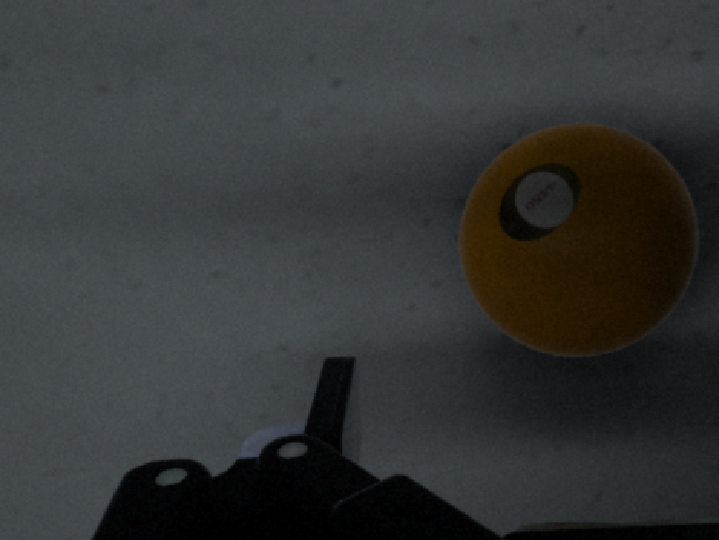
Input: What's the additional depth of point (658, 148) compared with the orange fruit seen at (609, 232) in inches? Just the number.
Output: 1.8
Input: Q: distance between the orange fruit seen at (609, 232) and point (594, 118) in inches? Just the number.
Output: 2.2
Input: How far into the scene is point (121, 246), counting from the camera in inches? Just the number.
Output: 8.6
